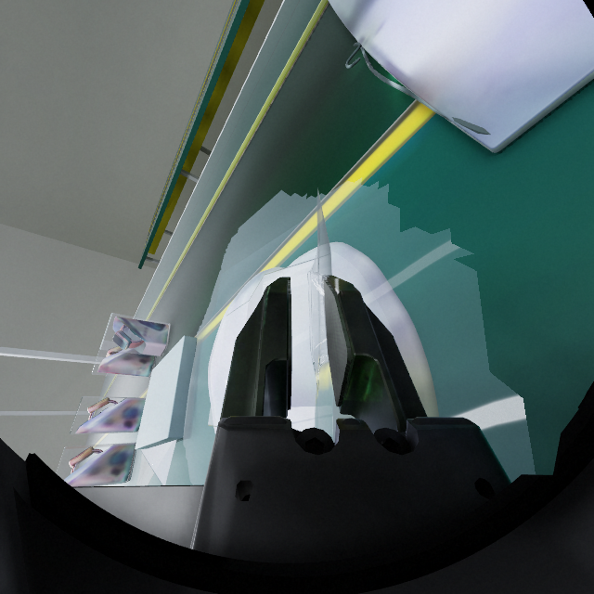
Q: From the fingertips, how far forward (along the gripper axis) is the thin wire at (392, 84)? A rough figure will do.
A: 16 centimetres
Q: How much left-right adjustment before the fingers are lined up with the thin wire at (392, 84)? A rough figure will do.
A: 7 centimetres right
